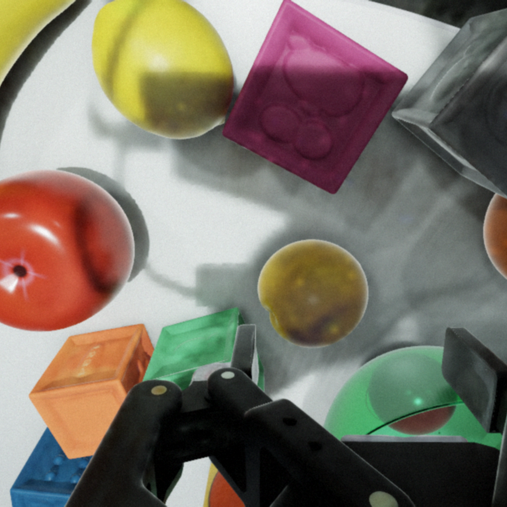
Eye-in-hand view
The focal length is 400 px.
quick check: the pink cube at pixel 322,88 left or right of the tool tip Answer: left
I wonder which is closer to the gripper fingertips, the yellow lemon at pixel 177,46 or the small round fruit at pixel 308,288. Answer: small round fruit
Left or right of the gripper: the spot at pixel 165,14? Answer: left
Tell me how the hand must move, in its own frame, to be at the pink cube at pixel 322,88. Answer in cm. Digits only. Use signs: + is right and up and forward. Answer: -1.1, 10.0, 0.8
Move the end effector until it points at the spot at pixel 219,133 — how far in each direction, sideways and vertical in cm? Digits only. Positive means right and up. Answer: -5.7, 8.5
